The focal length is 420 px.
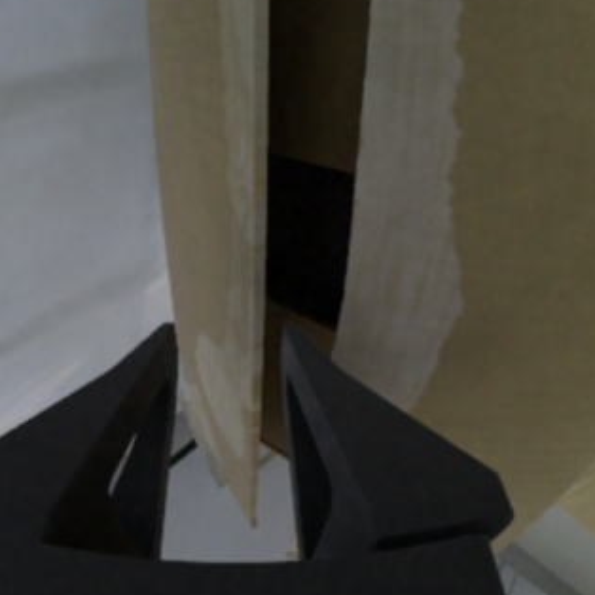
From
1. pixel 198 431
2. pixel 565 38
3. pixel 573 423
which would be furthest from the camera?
pixel 198 431

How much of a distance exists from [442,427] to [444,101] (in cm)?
9.4

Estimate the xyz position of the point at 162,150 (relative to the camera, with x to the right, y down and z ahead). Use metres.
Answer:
(-0.062, -0.068, 0.177)

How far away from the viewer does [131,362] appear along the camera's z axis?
0.080 m

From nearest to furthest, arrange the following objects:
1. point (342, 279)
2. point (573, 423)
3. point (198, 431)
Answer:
point (573, 423) → point (342, 279) → point (198, 431)

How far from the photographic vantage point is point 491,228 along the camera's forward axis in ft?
0.271

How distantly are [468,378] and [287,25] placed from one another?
12.9 cm

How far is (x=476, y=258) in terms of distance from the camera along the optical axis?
87mm

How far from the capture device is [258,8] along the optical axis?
7.5 cm

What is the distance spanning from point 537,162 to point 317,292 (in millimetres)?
148

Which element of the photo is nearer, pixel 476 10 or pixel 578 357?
pixel 476 10

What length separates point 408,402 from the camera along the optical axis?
11.5 cm

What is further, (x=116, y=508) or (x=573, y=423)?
(x=573, y=423)

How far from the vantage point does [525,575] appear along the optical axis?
128.1 centimetres

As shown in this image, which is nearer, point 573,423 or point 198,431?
point 573,423

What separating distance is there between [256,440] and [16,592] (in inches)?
5.36

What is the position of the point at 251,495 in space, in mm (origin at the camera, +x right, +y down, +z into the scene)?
(-21, 99, 191)

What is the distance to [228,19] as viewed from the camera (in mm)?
86

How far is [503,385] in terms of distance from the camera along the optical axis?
109mm

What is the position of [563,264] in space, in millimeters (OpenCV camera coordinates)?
(64, -7, 85)

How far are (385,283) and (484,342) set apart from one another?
33 mm

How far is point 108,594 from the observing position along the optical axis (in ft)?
0.105

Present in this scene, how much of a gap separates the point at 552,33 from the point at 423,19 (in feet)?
0.087
